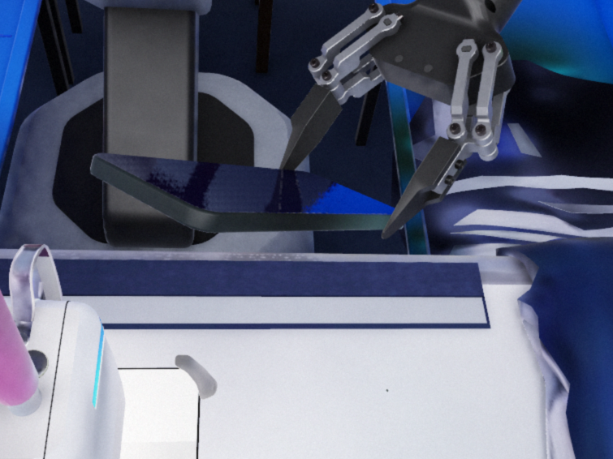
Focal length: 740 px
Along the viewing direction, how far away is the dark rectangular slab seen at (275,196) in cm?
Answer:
33.9 cm
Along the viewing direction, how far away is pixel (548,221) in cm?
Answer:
91.9 cm
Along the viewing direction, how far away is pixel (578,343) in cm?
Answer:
57.9 cm
